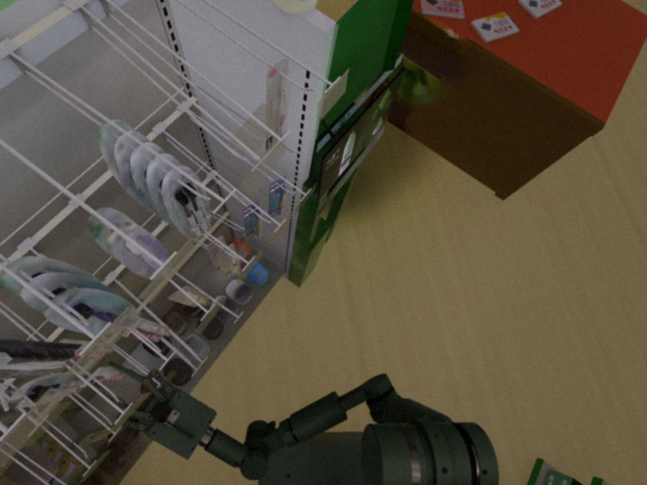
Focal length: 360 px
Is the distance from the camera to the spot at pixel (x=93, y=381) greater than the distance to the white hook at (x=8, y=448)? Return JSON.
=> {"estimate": true}
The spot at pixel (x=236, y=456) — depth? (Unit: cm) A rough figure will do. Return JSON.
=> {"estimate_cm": 72}
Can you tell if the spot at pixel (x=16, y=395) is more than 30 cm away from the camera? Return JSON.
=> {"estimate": true}
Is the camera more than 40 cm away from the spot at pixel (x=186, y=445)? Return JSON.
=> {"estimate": true}
